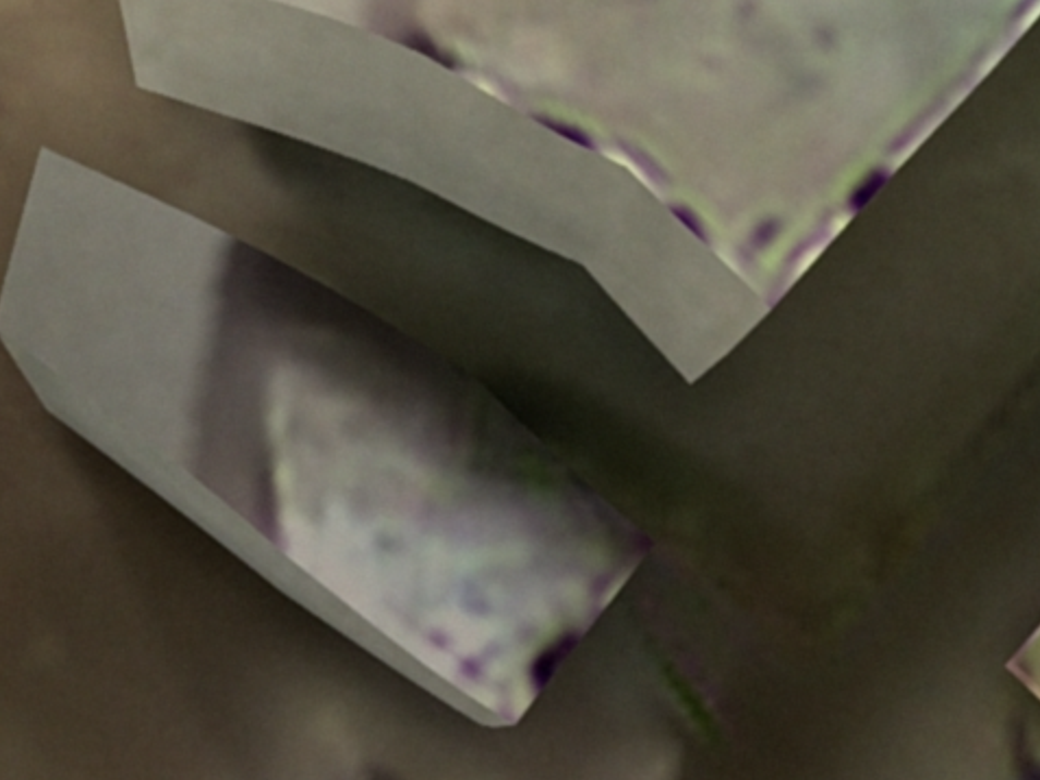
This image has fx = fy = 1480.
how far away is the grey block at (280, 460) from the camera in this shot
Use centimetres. about 22.5 cm
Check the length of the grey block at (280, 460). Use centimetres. about 10.6 cm
